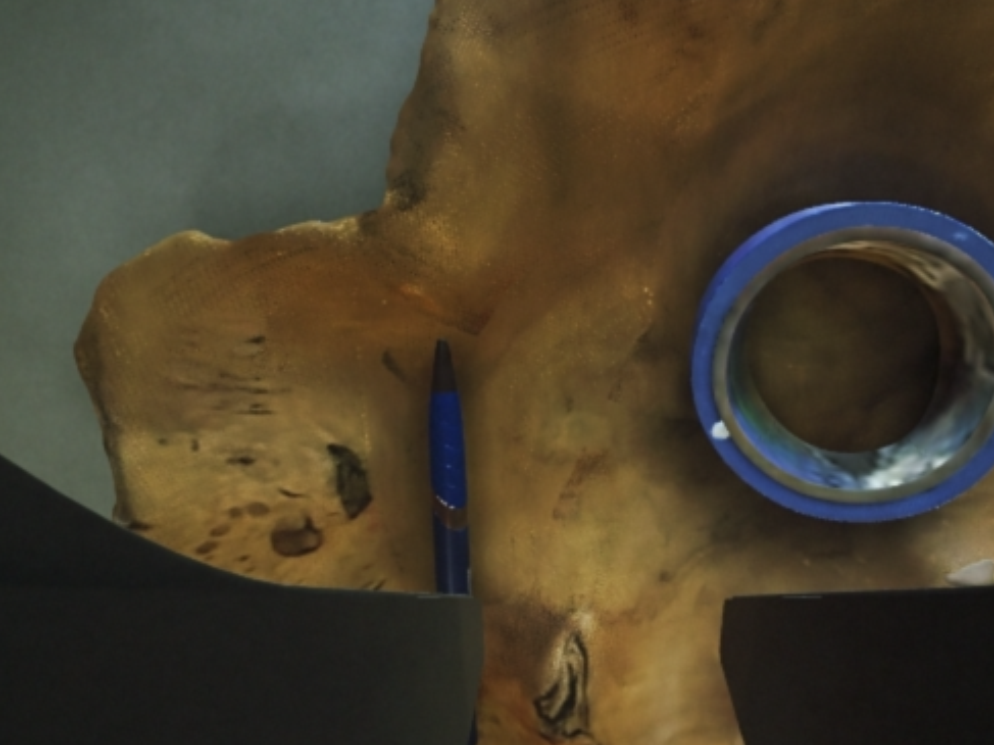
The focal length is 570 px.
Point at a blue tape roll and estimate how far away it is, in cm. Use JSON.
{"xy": [976, 282], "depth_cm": 15.5}
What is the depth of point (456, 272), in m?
0.160
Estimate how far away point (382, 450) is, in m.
0.177
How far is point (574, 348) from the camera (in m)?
0.194
